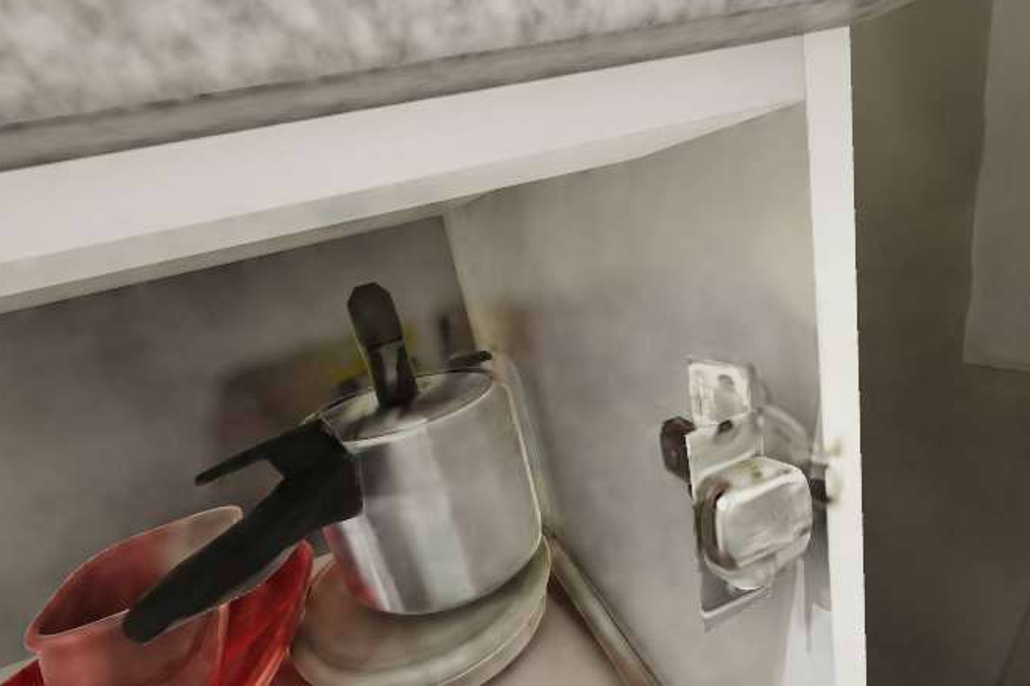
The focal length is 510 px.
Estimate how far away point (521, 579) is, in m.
0.42
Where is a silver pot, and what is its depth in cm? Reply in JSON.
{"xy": [390, 541], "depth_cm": 37.5}
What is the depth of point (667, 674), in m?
0.33
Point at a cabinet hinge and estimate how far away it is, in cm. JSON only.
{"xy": [728, 457], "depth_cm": 13.0}
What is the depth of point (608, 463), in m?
0.31
